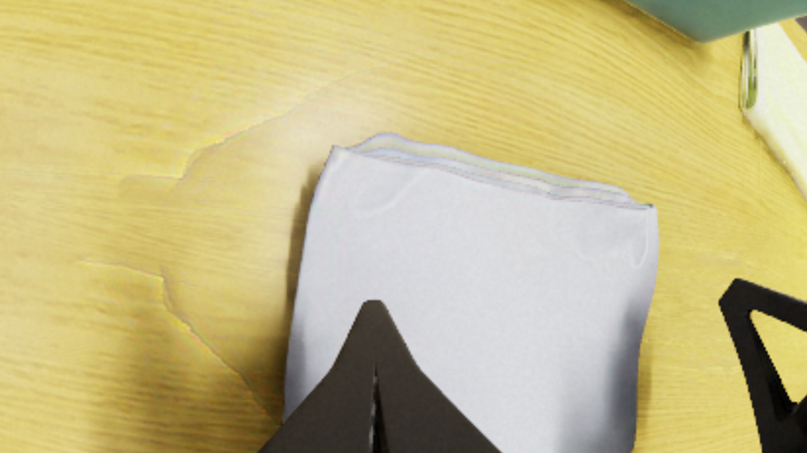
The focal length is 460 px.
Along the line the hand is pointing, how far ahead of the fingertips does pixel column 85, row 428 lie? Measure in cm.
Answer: 0.9
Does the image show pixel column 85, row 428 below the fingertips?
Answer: yes
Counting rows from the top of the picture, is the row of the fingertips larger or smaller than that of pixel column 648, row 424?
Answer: smaller
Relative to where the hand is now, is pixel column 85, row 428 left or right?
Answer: left
